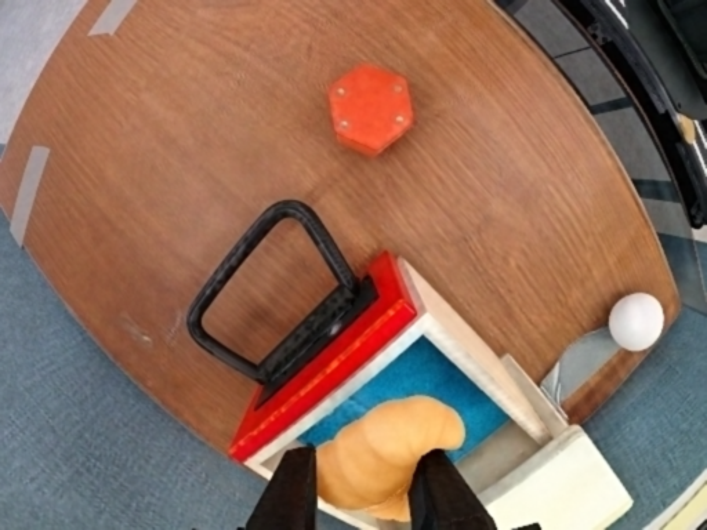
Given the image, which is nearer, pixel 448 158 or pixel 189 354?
pixel 448 158

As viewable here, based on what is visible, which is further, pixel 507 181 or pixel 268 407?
pixel 507 181

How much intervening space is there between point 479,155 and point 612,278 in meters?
0.15

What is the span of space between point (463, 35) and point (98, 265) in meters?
0.31

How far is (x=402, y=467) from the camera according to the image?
85mm

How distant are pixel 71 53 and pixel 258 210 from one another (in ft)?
0.75

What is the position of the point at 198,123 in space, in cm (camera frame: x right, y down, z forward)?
(-9.9, -9.0, 18.1)

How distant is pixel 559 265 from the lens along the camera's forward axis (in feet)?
0.66

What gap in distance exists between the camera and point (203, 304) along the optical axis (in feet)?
0.54

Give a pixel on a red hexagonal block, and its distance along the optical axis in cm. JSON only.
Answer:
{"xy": [365, 93], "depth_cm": 14.2}

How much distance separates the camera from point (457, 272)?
0.20 m

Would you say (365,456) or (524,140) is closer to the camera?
(365,456)

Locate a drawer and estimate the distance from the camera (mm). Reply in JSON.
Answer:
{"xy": [399, 316], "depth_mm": 118}

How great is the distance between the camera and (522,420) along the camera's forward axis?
0.424 feet

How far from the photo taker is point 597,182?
18.7cm

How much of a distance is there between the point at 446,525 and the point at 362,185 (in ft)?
0.56

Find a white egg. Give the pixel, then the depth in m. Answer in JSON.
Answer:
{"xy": [640, 329], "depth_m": 0.173}

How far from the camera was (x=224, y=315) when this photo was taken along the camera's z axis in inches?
8.32

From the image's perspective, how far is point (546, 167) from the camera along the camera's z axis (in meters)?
0.19

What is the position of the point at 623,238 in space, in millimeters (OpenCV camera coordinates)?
(209, -21, 196)

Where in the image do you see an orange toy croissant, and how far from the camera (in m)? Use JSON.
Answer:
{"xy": [376, 439], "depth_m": 0.085}
